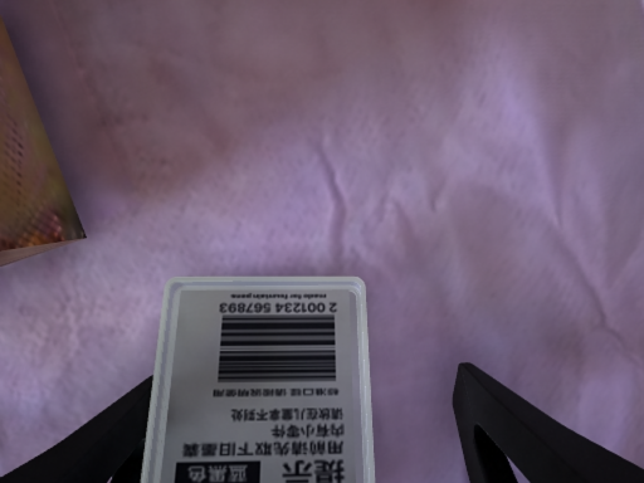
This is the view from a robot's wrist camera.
> Exercise: find the lateral displacement from the fingertips to the spot at (11, 88).
6.9 centimeters to the left
> Break down the path from the hand to the spot at (32, 189) into its three gripper-frame parts.
6.2 centimeters to the left, 5.2 centimeters up and 0.9 centimeters forward
> What two moves in the plane at right angles to the fingers would put the TCP in line with the spot at (326, 291)?
0.4 centimeters to the right and 2.3 centimeters up
> The spot at (11, 88): how far above or below the gripper axis, as the wrist camera sees it?
7.1 centimeters up
> If we only count the gripper's forward direction, how far is the spot at (11, 88) from the fingertips?
2.3 centimeters
